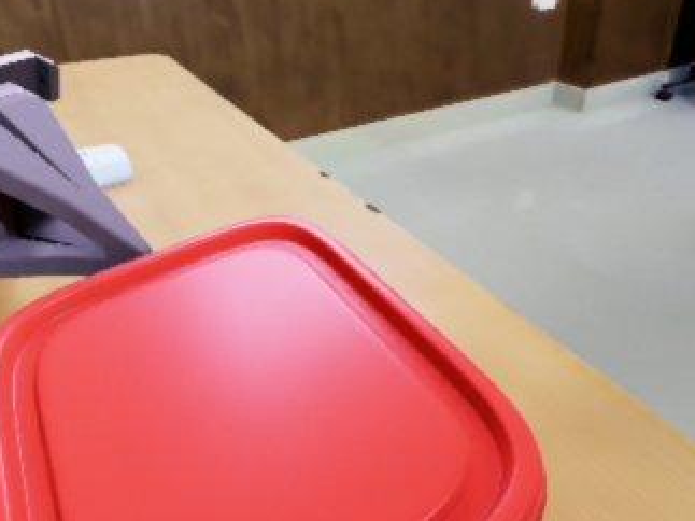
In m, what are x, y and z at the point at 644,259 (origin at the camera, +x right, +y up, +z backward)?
(0.638, 0.004, -1.147)

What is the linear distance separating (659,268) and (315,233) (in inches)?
44.22

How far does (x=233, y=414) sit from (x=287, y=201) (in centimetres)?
30.0

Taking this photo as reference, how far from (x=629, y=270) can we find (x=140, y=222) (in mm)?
1014

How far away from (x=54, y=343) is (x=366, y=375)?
98 millimetres

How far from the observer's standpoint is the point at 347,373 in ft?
0.526

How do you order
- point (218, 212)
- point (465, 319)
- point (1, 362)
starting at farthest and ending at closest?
1. point (218, 212)
2. point (465, 319)
3. point (1, 362)

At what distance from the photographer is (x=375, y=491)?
0.434 ft

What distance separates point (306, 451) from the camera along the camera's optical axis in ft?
0.467

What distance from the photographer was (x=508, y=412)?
14.2 cm

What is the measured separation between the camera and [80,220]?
0.679ft

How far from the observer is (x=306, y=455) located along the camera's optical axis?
5.57 inches

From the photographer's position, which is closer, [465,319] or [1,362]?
[1,362]

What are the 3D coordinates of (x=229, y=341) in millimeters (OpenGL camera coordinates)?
(-34, -24, -175)

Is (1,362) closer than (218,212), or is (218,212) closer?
(1,362)

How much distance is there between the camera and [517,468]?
5.12 inches

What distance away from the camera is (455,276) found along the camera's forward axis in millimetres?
342
